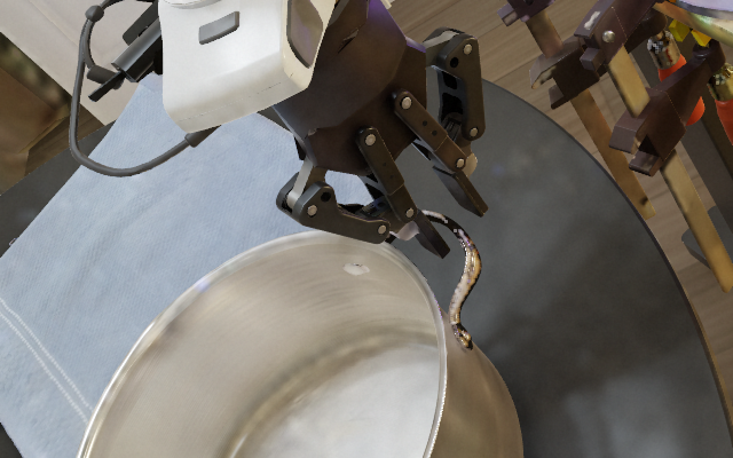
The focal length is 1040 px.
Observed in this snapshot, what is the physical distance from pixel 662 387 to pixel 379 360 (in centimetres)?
19.2

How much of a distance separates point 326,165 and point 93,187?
0.558 meters

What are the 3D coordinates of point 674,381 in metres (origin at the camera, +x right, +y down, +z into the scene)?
(0.164, 0.082, 0.557)

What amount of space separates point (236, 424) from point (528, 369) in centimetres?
21.2

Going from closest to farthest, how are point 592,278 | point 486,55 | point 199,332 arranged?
point 592,278
point 199,332
point 486,55

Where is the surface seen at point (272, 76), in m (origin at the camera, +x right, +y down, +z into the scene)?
(-0.037, -0.061, 0.413)

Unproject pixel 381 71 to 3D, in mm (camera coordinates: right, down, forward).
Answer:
(7, -74, 493)

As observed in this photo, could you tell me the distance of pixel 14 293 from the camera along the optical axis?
99.2 centimetres

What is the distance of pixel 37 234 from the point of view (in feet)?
3.382

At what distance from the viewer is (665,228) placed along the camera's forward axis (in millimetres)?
1568

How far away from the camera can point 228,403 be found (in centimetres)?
70.2

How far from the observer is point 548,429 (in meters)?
0.583

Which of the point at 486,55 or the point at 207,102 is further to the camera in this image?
the point at 486,55

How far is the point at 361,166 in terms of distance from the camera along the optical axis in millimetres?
539

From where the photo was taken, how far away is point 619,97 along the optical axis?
1.784 metres

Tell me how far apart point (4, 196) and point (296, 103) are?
735mm

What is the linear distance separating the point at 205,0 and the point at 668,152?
1.330 ft

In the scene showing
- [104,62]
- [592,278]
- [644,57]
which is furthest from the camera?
[104,62]

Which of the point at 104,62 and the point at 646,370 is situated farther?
the point at 104,62

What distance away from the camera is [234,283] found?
25.84 inches

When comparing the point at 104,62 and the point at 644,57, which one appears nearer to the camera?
the point at 644,57

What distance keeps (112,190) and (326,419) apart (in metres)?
0.424

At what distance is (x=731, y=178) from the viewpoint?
1.115m
